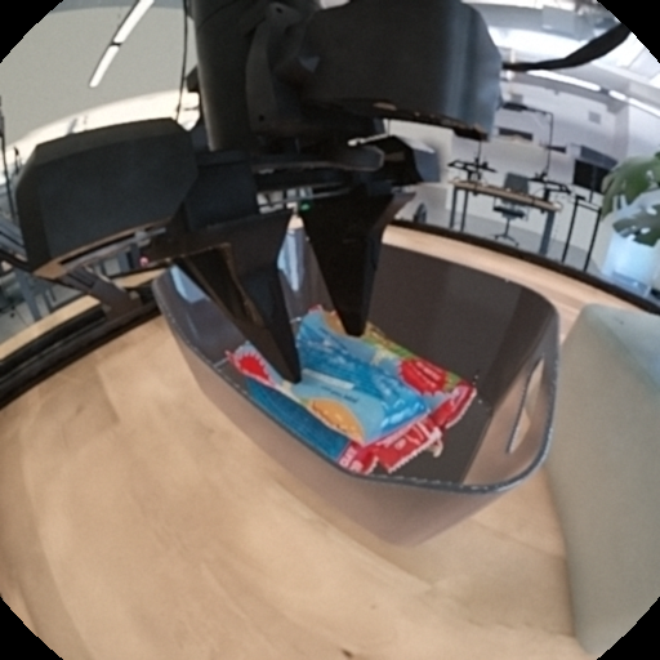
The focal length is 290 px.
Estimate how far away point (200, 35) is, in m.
0.062
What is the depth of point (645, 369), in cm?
7.5
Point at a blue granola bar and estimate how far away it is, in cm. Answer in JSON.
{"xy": [369, 407], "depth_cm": 10.3}
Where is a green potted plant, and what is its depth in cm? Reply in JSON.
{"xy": [629, 190], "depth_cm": 6.1}
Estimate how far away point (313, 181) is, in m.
0.112
